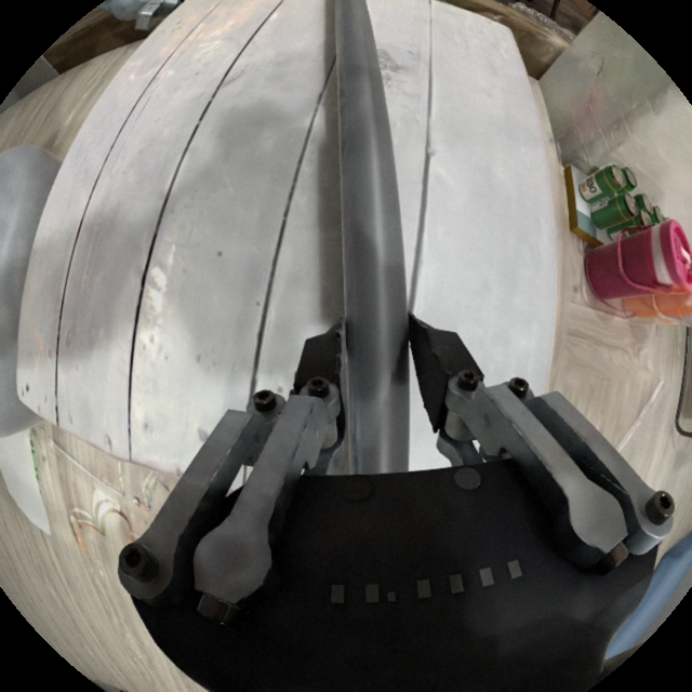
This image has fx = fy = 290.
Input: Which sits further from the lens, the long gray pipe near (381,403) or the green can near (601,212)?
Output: The green can
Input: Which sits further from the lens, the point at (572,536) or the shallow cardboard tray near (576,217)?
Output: The shallow cardboard tray near (576,217)
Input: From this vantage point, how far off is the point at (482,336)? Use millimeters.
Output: 174 millimeters
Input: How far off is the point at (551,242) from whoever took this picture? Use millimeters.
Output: 177 millimeters
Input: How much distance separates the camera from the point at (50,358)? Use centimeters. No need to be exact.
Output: 15 centimeters
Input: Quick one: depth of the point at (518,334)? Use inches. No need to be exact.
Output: 7 inches
